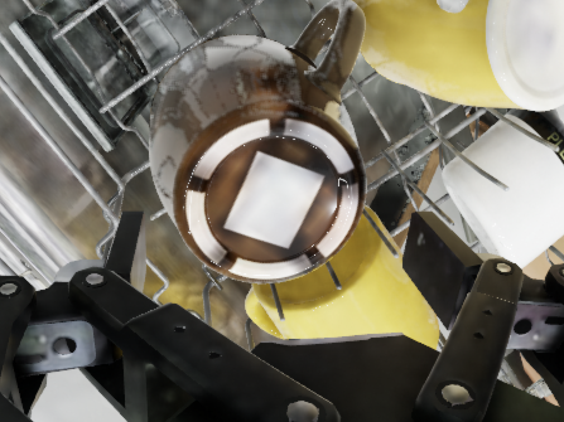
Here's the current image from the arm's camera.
Identify the one closer to the camera: pixel [114, 367] or the yellow mug at [457, 25].
1) the yellow mug at [457, 25] 2) pixel [114, 367]
Answer:
2)
Depth to the brown mug at [278, 141], please.
1) 17.2 cm 2) 41.1 cm 3) 26.6 cm
Answer:
1)
For the log: distance between the yellow mug at [457, 25] and the brown mug at [278, 141]?
1) 16.0 cm 2) 63.3 cm 3) 31.8 cm 4) 8.0 cm
Answer:
4)
camera to pixel [245, 355] distance pls
1) 8.3 cm 2) 4.6 cm 3) 15.0 cm
Answer:
1)
